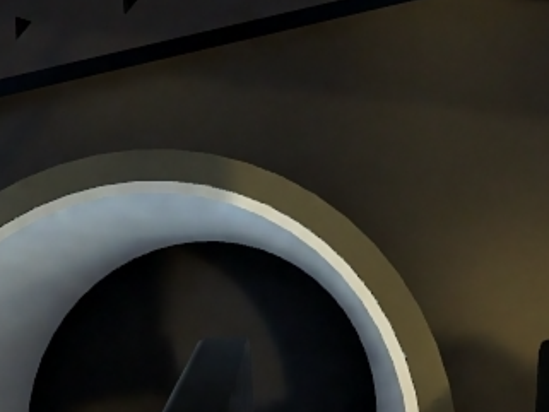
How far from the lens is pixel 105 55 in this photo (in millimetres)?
144

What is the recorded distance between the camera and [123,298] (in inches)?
5.48

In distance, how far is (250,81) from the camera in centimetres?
14.8

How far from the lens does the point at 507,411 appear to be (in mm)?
127

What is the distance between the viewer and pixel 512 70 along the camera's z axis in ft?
0.472

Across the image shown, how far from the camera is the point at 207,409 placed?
60 millimetres

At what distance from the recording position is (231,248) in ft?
0.459

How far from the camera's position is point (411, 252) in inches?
5.37
